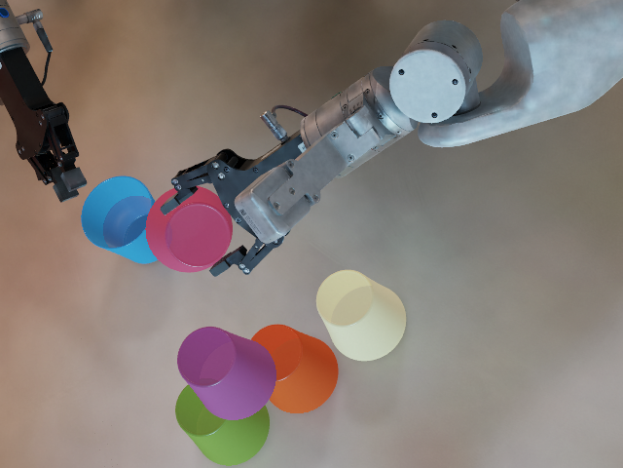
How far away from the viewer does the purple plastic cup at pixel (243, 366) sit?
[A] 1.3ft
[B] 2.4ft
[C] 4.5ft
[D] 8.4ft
C
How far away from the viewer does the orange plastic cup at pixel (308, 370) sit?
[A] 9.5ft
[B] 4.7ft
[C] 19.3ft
B
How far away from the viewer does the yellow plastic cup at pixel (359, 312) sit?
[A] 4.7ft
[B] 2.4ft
A
